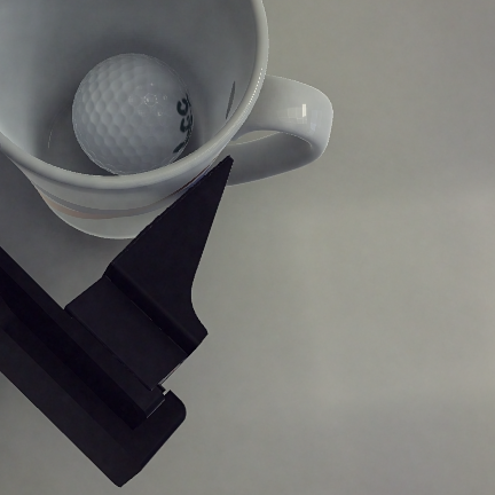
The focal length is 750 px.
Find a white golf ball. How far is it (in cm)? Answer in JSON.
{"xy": [136, 133], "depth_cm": 25.0}
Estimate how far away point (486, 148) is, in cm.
32.1
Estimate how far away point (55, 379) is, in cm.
18.4
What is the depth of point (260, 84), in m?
0.20
